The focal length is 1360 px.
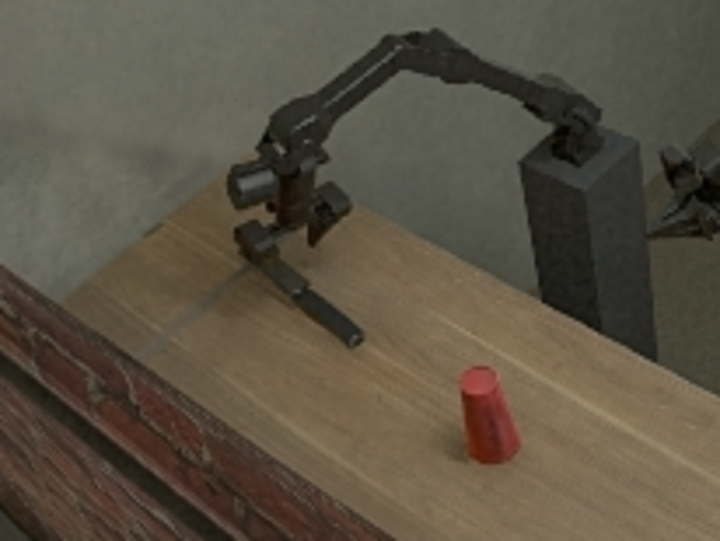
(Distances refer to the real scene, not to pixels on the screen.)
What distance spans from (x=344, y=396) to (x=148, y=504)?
77.3 centimetres

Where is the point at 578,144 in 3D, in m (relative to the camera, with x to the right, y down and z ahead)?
(0.350, -0.200, 2.231)

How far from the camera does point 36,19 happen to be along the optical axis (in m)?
2.06

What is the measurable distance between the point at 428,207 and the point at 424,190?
4.7cm

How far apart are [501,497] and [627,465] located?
0.17 meters

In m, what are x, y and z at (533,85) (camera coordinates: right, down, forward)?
(0.262, -0.280, 2.117)

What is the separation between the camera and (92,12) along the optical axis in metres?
2.12

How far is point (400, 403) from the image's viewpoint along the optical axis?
197.1cm

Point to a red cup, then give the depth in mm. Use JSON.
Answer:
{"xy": [491, 424], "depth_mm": 1805}

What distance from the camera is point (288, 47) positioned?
243.2 cm

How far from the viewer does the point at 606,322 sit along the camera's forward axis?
95.74 inches

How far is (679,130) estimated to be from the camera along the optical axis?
11.347 feet

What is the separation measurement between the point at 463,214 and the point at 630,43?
0.58 metres

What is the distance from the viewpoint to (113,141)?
2.24m

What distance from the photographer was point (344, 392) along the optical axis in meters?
2.01
